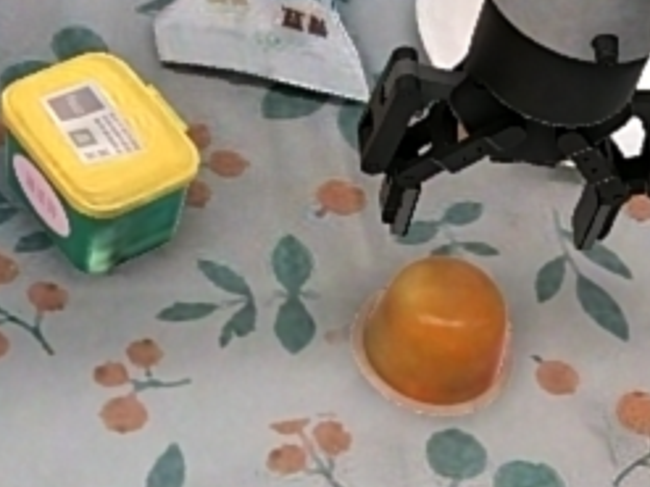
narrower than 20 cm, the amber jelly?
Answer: Yes.
